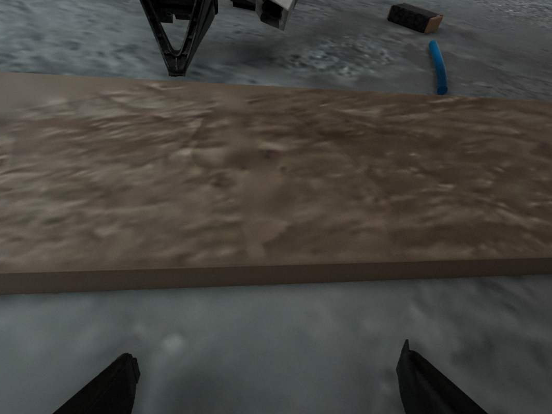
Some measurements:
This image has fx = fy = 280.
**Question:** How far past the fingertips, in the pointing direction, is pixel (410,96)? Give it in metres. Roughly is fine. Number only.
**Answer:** 0.19

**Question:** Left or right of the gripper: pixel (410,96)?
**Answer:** right

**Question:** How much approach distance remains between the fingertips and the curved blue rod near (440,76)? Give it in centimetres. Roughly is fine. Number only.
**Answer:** 27

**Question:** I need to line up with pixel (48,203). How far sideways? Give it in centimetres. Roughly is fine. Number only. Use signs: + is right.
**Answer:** -10

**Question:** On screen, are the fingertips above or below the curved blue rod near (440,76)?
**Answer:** below

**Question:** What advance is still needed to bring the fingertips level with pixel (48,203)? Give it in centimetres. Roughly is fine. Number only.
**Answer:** 5

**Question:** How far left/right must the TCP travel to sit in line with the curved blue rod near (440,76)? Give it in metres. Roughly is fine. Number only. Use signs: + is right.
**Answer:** 0.18

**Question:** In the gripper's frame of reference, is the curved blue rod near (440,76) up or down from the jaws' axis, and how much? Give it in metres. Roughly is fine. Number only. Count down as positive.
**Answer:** -0.09

